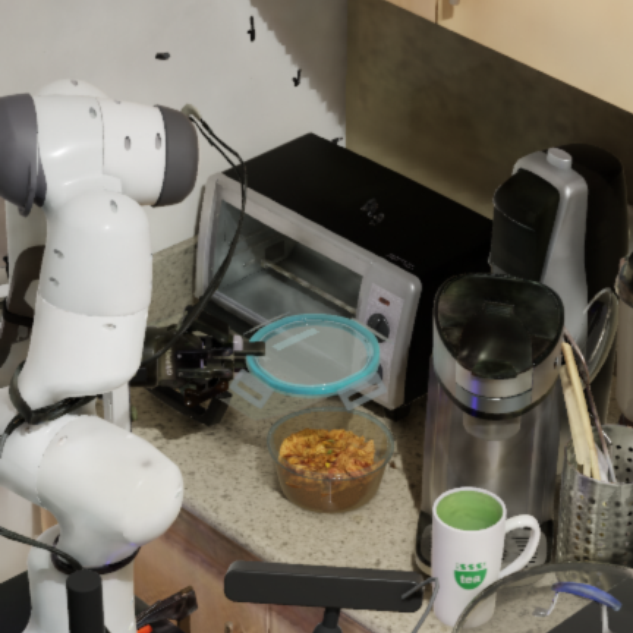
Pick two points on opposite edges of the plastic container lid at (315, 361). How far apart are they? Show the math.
True span ≈ 16.1 cm
Edges: (246, 359), (379, 364)
Span in pixels = √((379 - 246)² + (364 - 359)²) = 133 px
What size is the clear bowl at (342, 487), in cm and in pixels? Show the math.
True span ≈ 14.1 cm
Edges: (274, 460), (389, 460)
Span in pixels = 389 - 274 = 115 px
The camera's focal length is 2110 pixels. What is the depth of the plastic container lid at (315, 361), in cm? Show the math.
Distance = focal length · true span / span in pixels = 2110 · 16.1 / 133 = 255.4 cm
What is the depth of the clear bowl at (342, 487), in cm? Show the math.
Distance = focal length · true span / span in pixels = 2110 · 14.1 / 115 = 258.7 cm
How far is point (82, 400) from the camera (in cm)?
218.2
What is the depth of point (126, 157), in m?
2.105
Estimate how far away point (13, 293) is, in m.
2.299
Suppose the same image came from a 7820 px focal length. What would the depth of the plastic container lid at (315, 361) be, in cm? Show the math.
Distance = focal length · true span / span in pixels = 7820 · 16.1 / 133 = 946.6 cm
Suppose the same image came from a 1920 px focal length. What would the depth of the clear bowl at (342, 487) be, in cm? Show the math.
Distance = focal length · true span / span in pixels = 1920 · 14.1 / 115 = 235.4 cm
